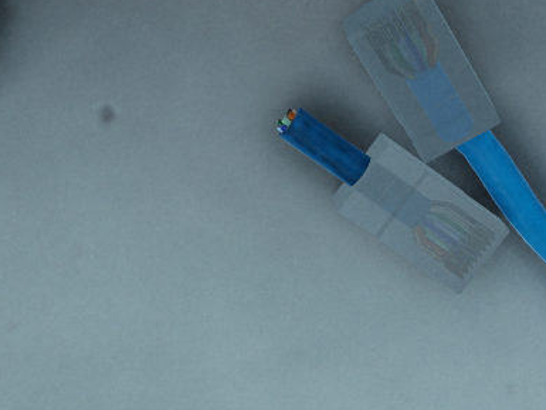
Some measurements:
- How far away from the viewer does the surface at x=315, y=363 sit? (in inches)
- about 7.1 inches
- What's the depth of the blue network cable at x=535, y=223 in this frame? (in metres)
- about 0.168 metres
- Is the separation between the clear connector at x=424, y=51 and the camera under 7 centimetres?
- no
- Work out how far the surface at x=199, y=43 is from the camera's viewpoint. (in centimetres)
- about 16.6 centimetres
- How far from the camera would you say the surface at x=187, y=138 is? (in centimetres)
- about 17.0 centimetres
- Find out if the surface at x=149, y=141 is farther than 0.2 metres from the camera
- no
